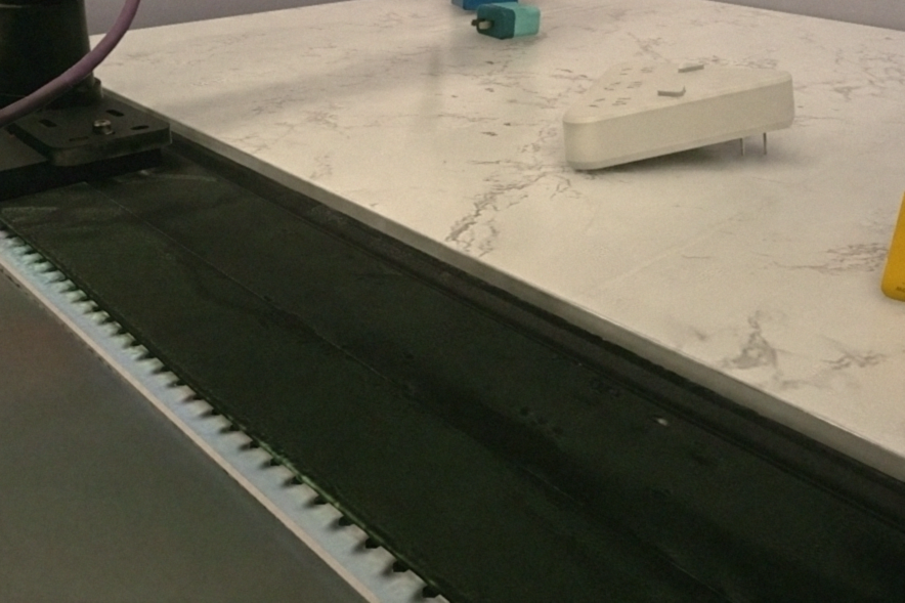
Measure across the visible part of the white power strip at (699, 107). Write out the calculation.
True size ≈ 13.4 cm
Edge pixels: (562, 119), (794, 99)
Apparent size = √((794 − 562)² + (119 − 99)²) = 233 px
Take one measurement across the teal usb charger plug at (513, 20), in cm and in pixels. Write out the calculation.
True size ≈ 6.4 cm
Edge pixels: (470, 20), (539, 20)
Apparent size = 539 − 470 = 69 px
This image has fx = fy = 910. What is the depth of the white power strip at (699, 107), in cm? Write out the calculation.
Depth = focal length × true size ÷ apparent size = 910 × 13.4 ÷ 233 = 52.3 cm
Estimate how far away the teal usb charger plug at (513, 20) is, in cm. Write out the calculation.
Depth = focal length × true size ÷ apparent size = 910 × 6.4 ÷ 69 = 84.4 cm
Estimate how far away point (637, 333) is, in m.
0.351
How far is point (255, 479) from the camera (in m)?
0.266
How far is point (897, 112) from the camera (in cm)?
63.7
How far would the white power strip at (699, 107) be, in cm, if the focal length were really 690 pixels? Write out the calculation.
Depth = focal length × true size ÷ apparent size = 690 × 13.4 ÷ 233 = 39.7 cm
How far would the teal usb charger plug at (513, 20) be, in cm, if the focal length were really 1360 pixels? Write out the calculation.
Depth = focal length × true size ÷ apparent size = 1360 × 6.4 ÷ 69 = 126.1 cm
